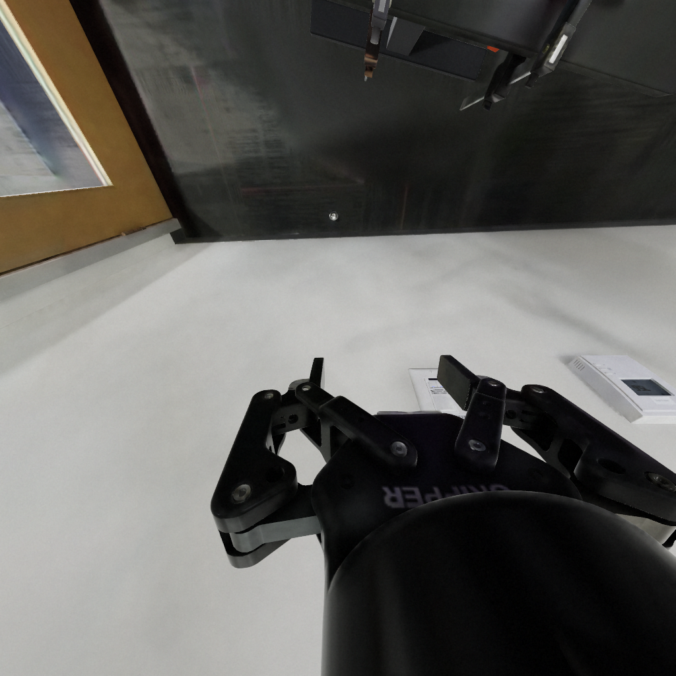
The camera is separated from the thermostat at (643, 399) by 0.305 metres.
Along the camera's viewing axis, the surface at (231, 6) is 0.731 metres out.
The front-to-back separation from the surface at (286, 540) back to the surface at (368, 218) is 1.060 metres.
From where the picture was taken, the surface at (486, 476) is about 0.067 metres away.
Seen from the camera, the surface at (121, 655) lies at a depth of 0.176 metres.
